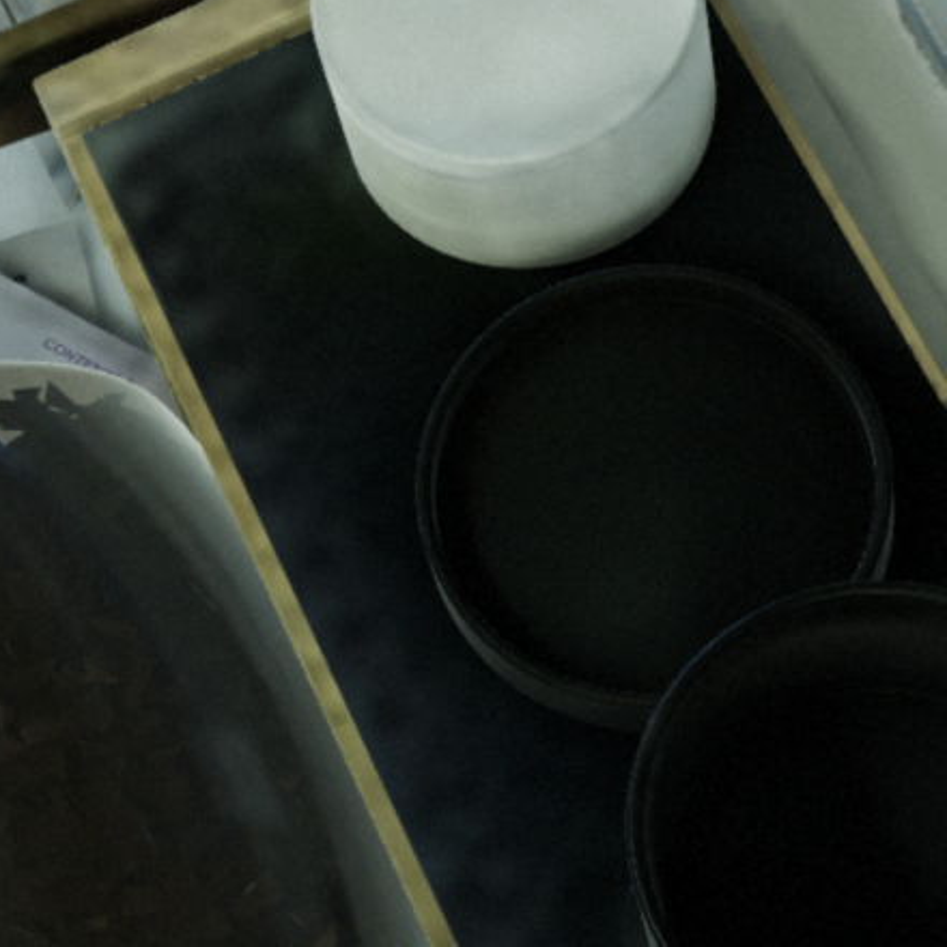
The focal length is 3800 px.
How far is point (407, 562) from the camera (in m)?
0.624
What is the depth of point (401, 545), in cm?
62.6
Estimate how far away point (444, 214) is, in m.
0.632
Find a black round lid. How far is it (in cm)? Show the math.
Location: (582, 410)
Edge pixels: (445, 604), (843, 351)
Size in the image = √((843 - 445)² + (604 - 351)²) = 472 px
Physical size ≈ 7.6 cm
Distance from the camera = focal length × physical size / size in the image = 3800 × 7.6 / 472 = 61.2 cm
